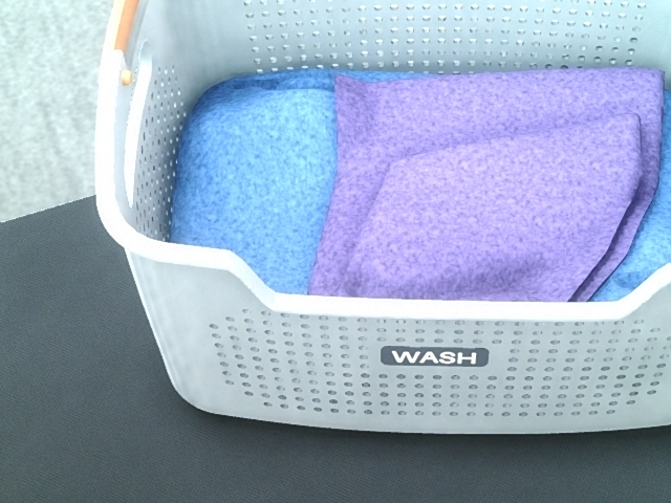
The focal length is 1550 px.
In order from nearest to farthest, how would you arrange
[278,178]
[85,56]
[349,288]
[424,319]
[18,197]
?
[424,319] → [349,288] → [278,178] → [18,197] → [85,56]

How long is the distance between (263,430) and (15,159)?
3.777ft

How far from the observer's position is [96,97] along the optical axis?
6.763 ft

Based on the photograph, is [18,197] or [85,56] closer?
[18,197]

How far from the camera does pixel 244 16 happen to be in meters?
0.98

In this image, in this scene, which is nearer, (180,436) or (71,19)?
(180,436)

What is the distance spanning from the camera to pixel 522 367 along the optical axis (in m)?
0.85

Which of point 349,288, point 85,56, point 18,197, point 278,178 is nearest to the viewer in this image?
point 349,288

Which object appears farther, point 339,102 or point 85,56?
point 85,56

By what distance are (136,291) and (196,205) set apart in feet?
0.27

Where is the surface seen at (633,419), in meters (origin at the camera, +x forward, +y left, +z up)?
(0.909, -0.175, -0.099)

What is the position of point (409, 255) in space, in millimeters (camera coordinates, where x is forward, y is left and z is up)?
(889, -42, -2)

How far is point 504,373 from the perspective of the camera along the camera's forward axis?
85.8 cm

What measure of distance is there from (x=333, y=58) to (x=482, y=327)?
276 mm

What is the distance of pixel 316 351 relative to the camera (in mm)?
850

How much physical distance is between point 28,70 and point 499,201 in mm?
1305

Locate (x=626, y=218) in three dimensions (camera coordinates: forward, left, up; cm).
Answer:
(90.5, -17.0, 1.9)

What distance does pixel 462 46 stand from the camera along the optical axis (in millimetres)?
1010

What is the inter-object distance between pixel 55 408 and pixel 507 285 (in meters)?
0.29

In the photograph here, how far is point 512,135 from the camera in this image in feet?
3.07

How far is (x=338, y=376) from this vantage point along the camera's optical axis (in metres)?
0.87

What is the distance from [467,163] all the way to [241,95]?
15.6cm

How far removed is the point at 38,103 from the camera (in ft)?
6.75
